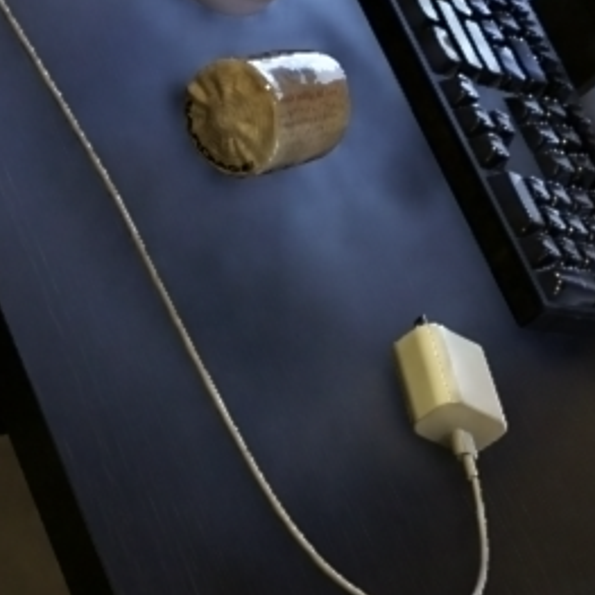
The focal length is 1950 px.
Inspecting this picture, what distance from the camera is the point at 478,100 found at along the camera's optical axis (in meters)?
1.055

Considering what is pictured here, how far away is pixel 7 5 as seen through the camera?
776 millimetres

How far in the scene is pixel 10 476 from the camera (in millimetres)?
1075

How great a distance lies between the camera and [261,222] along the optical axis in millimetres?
836

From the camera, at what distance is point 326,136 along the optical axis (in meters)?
0.858

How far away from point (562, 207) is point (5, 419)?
456 millimetres

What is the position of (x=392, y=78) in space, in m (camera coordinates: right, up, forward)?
(0.051, 0.118, 1.047)

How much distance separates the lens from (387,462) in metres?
0.800

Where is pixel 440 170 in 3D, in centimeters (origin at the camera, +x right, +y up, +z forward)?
(7.4, 6.6, 102.2)

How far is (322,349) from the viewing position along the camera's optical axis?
81.3cm

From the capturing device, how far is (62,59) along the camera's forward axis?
0.784m
